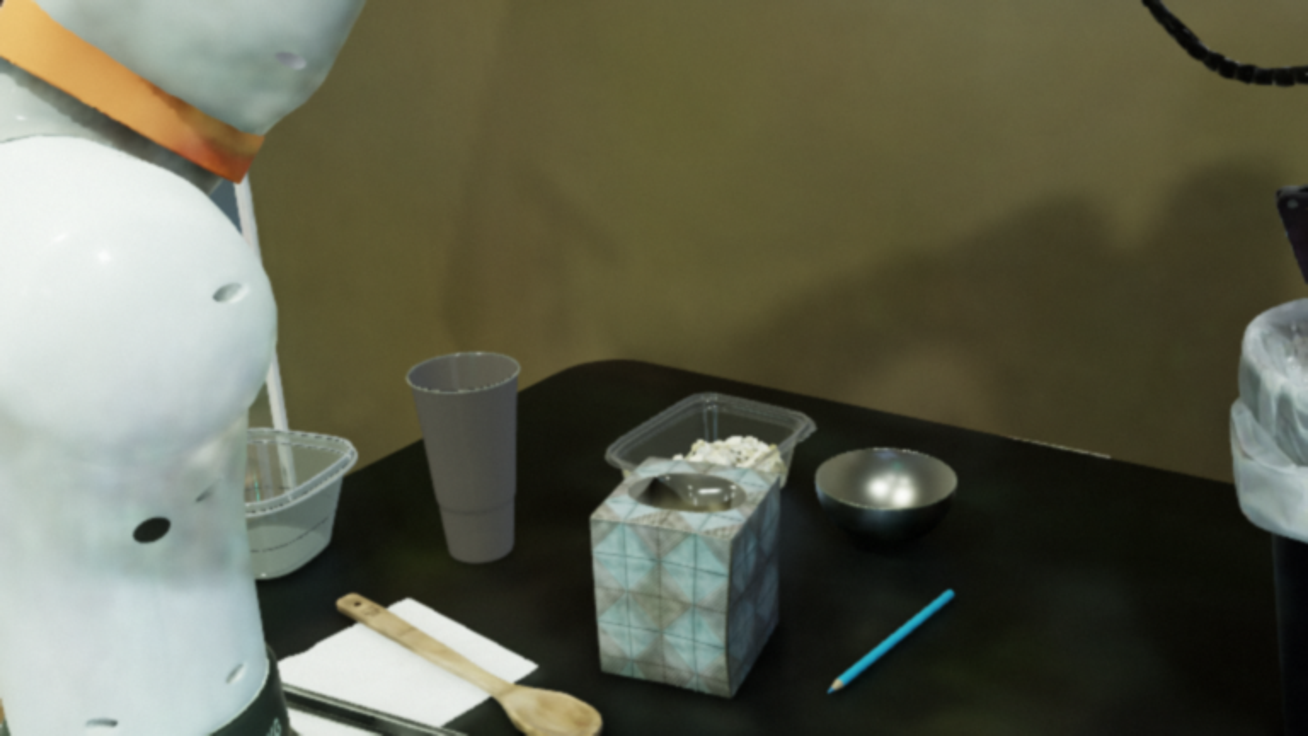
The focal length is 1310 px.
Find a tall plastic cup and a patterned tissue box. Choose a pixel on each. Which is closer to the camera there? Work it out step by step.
Tall plastic cup: at (472, 498), depth: about 113.2 cm
Patterned tissue box: at (719, 546), depth: about 91.5 cm
Comparison: 91.5 < 113.2
Closer: patterned tissue box
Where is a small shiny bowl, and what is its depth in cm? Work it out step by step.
Location: (845, 484)
Edge pixels: (819, 497), (953, 497)
Size in the image = 953 - 819 = 134 px
Actual size: about 11.4 cm
Distance = focal length * actual size / size in the image = 1310 * 11.4 / 134 = 111.4 cm
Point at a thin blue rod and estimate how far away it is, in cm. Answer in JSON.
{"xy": [850, 672], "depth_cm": 96.8}
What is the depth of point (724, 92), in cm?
145.2
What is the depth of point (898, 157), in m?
1.350
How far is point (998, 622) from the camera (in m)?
1.035
